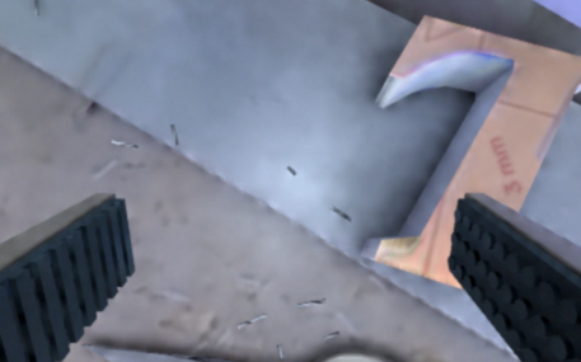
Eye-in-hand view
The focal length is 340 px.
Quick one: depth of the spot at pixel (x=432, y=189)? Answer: Depth: 17.0 cm.
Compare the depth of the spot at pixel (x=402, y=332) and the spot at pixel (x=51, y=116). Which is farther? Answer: The farther one is the spot at pixel (x=51, y=116).
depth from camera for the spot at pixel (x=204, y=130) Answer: 19.8 cm from the camera.
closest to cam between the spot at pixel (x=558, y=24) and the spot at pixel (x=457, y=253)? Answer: The spot at pixel (x=457, y=253) is nearer.
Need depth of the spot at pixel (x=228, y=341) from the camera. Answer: The spot at pixel (x=228, y=341) sits about 18.3 cm away.
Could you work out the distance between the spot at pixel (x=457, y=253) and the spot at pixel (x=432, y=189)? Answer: Straight line: 9.7 cm.
